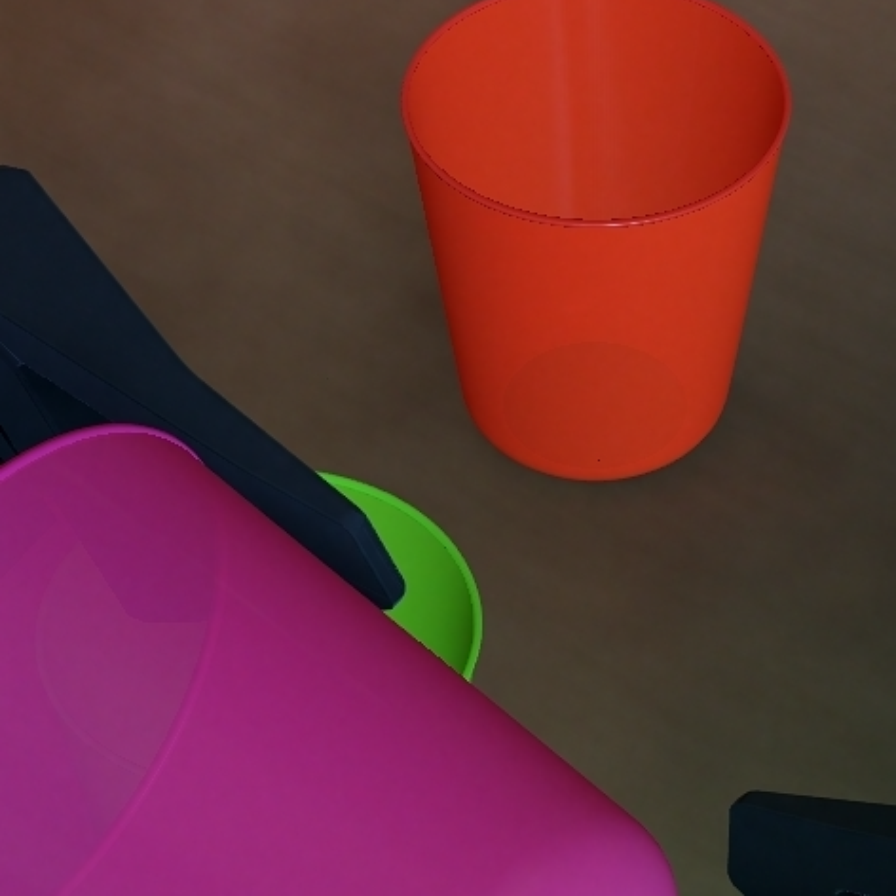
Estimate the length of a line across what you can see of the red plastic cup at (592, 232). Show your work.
Physical size ≈ 6.6 cm
Edge pixels: (429, 232), (762, 232)
Size in pixels = 762 − 429 = 333 px
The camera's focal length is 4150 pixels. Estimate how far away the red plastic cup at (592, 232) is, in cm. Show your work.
Depth = focal length × physical size ÷ size in pixels = 4150 × 6.6 ÷ 333 = 82.3 cm
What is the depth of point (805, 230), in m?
0.917
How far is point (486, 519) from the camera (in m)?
0.851
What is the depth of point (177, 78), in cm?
95.4
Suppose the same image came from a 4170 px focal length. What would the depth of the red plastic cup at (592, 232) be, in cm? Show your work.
Depth = focal length × physical size ÷ size in pixels = 4170 × 6.6 ÷ 333 = 82.6 cm
